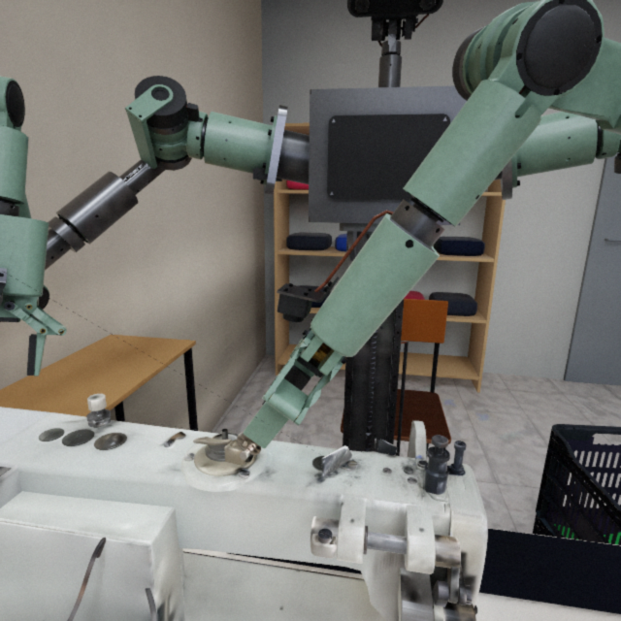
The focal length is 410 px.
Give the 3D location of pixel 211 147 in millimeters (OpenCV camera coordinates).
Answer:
(-181, -298, 750)

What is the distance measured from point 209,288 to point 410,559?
196.9 cm

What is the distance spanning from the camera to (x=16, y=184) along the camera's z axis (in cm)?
49.1

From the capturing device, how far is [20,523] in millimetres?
343

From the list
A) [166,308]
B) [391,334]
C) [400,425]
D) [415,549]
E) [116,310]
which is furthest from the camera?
[166,308]

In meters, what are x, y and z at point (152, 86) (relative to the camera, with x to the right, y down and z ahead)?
(-0.267, -0.378, 0.697)

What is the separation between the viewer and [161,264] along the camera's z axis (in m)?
1.650

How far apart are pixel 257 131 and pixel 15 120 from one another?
0.379 m

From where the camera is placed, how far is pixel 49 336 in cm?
108.7

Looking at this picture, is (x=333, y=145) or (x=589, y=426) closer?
(x=333, y=145)

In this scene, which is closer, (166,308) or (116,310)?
(116,310)

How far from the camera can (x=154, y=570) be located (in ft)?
1.103

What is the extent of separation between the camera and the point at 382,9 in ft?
2.251

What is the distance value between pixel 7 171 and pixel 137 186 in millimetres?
313

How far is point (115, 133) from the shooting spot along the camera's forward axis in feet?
4.328

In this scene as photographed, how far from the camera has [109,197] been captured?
73.7 cm

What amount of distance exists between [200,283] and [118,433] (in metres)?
1.671

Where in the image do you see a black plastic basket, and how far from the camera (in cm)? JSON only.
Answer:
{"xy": [552, 477], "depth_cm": 121.6}
